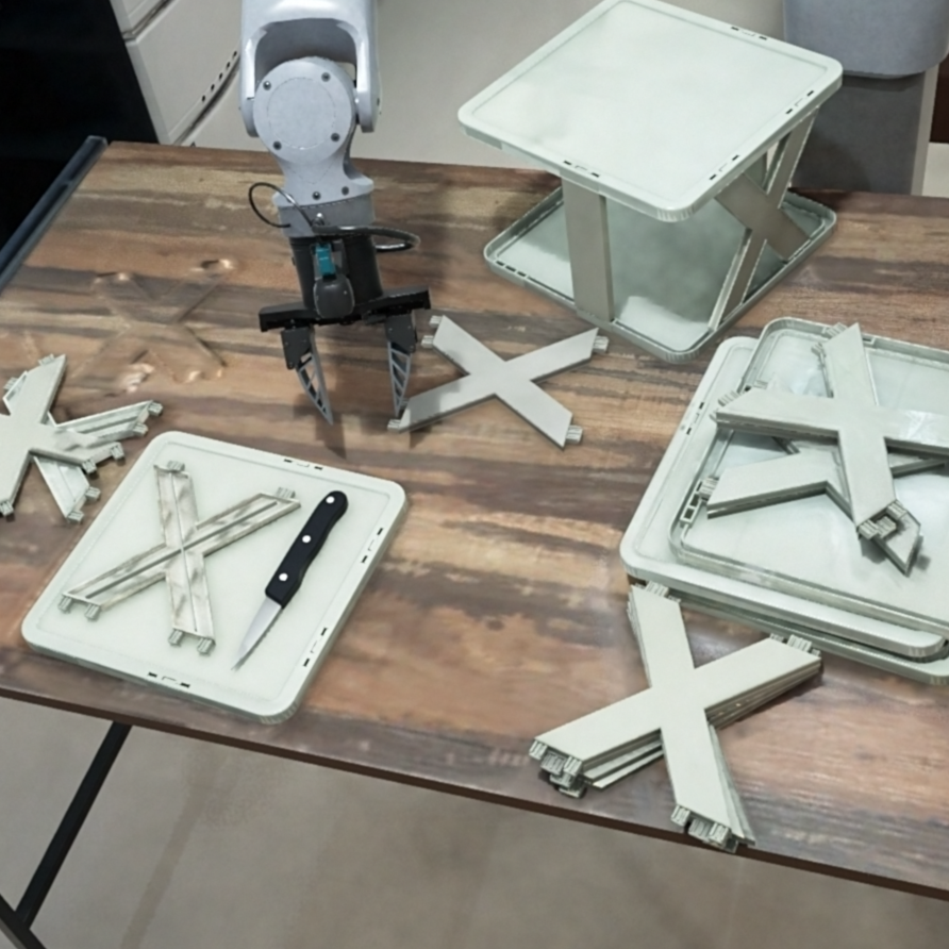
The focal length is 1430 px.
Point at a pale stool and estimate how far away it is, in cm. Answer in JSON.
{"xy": [638, 110], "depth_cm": 124.6}
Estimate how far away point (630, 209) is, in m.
1.42
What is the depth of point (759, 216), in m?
1.24
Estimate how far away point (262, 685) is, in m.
1.10
